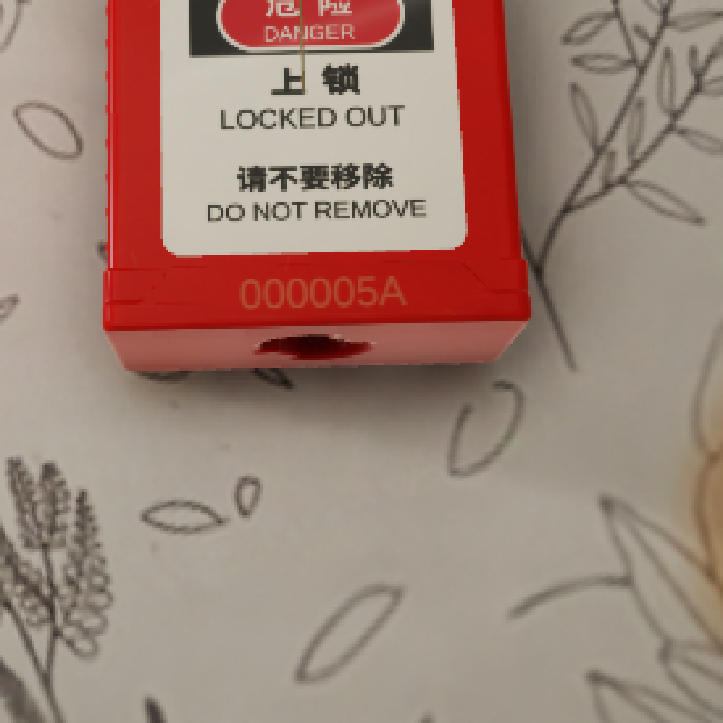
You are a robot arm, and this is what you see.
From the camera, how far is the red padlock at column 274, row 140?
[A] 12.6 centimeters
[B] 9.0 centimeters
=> [A]
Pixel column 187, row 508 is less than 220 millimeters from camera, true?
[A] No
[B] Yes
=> [B]
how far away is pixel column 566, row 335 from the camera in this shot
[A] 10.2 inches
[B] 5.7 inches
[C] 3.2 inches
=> [B]
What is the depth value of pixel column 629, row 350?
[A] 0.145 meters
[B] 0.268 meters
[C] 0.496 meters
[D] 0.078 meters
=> [A]
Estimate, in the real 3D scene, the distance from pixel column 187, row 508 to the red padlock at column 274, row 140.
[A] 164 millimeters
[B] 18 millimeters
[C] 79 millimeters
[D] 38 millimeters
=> [D]
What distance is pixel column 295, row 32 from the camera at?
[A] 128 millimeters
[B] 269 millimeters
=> [A]
